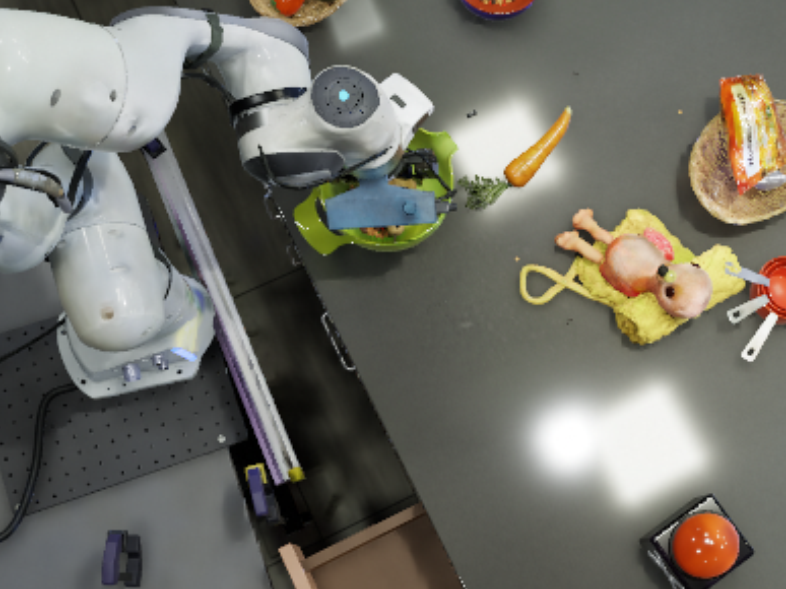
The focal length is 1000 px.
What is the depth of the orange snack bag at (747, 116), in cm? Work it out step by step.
Physical size ≈ 15.0 cm
Endpoints: (737, 77), (764, 178)
Size in pixels = √((764 − 737)² + (178 − 77)²) = 105 px
Depth = focal length × physical size / size in pixels = 1000 × 15.0 / 105 = 142.9 cm
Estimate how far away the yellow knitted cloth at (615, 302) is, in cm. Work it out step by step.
Physical size ≈ 23.7 cm
Endpoints: (524, 267), (678, 326)
Size in pixels = √((678 − 524)² + (326 − 267)²) = 165 px
Depth = focal length × physical size / size in pixels = 1000 × 23.7 / 165 = 143.6 cm
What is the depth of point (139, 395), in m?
1.533
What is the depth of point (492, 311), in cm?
145.2
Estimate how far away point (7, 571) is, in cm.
147.3
